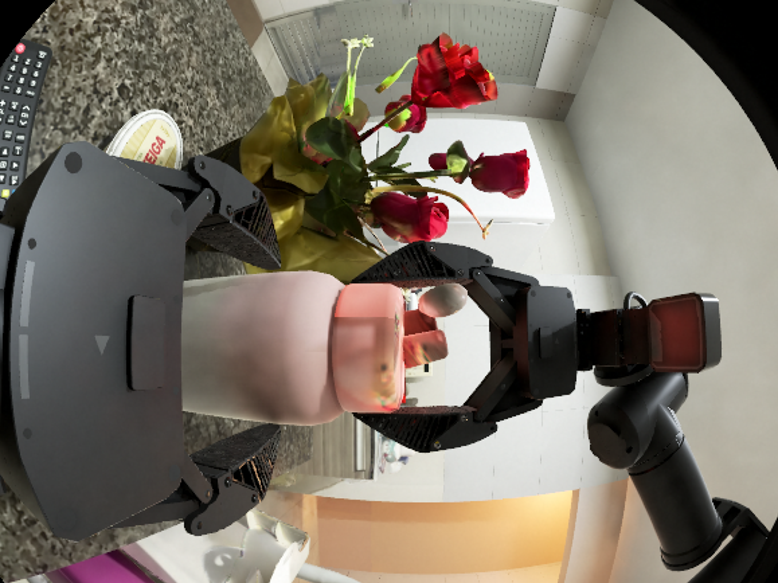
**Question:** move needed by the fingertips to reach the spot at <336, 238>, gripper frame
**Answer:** 1.5 centimeters to the right; 9.5 centimeters up; 6.5 centimeters forward

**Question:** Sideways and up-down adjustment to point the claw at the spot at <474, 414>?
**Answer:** 12.4 centimeters to the right; 4.6 centimeters down

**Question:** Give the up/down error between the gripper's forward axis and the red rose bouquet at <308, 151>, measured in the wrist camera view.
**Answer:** 19.9 centimeters up

